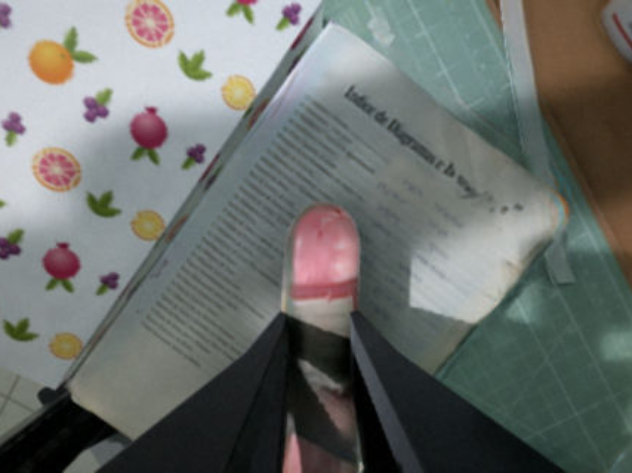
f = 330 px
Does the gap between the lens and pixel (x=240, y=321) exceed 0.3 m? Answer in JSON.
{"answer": false}
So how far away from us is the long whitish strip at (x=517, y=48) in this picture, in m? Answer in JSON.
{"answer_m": 0.196}
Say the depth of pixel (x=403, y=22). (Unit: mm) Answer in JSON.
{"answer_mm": 195}
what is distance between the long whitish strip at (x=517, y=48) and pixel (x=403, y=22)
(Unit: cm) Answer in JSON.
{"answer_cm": 6.8}
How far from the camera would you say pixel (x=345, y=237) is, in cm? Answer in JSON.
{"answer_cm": 10.5}
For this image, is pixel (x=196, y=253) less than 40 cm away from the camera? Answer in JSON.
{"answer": true}
